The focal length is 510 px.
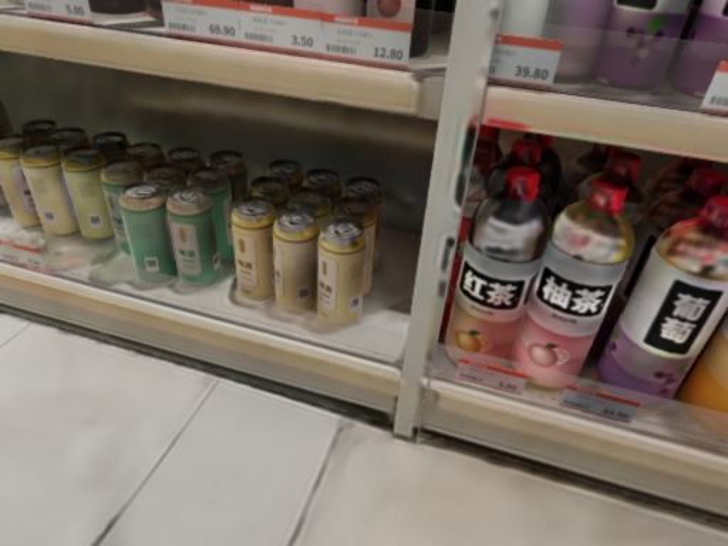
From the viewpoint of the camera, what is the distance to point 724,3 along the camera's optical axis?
0.41 meters

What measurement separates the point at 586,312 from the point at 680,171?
0.24 meters

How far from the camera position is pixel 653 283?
557 millimetres

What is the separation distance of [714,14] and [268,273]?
1.925ft

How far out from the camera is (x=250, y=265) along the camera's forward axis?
73.5 centimetres

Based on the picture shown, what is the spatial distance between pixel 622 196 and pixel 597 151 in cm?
16.9

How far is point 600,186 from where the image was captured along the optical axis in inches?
20.76

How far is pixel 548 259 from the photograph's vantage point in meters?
0.58

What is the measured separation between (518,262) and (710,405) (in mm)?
301

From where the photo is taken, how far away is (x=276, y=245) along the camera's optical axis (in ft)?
2.28

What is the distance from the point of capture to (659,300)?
1.819 feet

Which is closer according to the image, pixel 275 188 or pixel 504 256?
pixel 504 256

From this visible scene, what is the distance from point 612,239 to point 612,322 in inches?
7.88

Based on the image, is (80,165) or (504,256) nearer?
(504,256)

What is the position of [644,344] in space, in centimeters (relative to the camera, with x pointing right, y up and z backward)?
(32.5, -8.3, -58.4)

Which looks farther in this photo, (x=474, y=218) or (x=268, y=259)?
(x=268, y=259)

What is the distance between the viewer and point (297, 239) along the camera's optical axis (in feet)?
2.23

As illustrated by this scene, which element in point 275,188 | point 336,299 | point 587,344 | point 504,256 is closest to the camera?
point 504,256

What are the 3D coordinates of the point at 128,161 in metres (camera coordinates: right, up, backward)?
(-0.379, 0.180, -0.815)

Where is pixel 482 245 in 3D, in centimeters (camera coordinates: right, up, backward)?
(13.4, 3.1, -57.1)

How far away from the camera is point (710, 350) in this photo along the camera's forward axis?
606 mm

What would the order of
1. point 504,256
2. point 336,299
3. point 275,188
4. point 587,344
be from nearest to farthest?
point 504,256 → point 587,344 → point 336,299 → point 275,188

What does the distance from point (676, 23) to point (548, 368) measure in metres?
0.39
